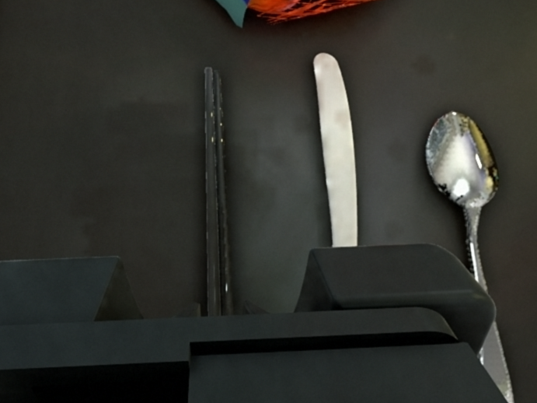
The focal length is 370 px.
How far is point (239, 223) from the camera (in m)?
0.191
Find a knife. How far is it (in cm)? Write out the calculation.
Pixel: (343, 226)
Endpoints: (322, 151), (353, 147)
Apparent size = √((353 - 322)² + (151 - 147)²) = 31 px
Physical size ≈ 1.7 cm
Depth = focal length · physical size / apparent size = 370 · 1.7 / 31 = 20.3 cm
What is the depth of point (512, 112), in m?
0.198
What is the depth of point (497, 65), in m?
0.202
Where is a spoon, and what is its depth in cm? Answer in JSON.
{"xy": [473, 169], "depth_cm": 18.3}
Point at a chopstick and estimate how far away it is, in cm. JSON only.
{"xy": [224, 302], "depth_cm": 18.0}
